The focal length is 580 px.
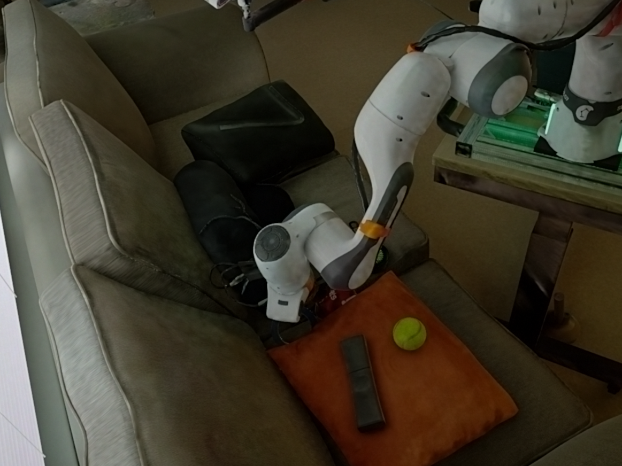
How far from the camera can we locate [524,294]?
153.8 cm

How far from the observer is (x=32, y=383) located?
1280 millimetres

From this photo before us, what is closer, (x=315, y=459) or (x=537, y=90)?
(x=315, y=459)

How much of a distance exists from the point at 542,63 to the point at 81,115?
108.7cm

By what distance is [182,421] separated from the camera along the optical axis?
832 mm

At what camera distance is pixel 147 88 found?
6.685 ft

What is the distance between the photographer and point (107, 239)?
1.03 meters

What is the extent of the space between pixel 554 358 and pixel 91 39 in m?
1.83

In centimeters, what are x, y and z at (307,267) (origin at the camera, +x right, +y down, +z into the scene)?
(-0.7, 6.6, 110.2)

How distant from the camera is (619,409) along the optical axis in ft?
5.29

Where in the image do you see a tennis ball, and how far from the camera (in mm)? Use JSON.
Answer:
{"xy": [406, 332], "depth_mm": 1125}

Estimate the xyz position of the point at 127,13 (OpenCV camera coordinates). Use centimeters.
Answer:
(-78.1, -93.2, 245.0)

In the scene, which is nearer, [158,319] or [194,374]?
[194,374]

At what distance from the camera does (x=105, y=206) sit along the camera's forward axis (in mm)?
1076

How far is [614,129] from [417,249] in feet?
1.77

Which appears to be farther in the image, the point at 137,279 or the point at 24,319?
the point at 24,319

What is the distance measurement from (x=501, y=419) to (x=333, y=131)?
1757 mm

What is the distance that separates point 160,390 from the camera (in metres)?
0.86

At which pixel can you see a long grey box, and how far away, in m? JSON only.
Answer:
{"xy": [367, 421], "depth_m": 1.040}
